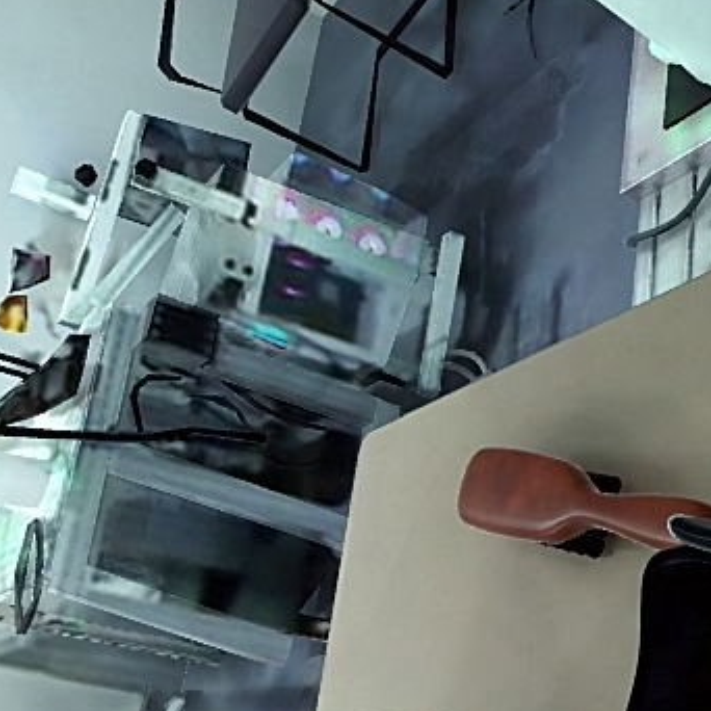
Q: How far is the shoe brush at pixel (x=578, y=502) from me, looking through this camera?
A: Approx. 37.4 centimetres
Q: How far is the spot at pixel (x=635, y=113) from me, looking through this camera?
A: Approx. 69.7 centimetres
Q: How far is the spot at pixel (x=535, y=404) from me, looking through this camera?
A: Approx. 47.5 centimetres
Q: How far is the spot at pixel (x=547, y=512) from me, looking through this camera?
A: Approx. 38.8 centimetres
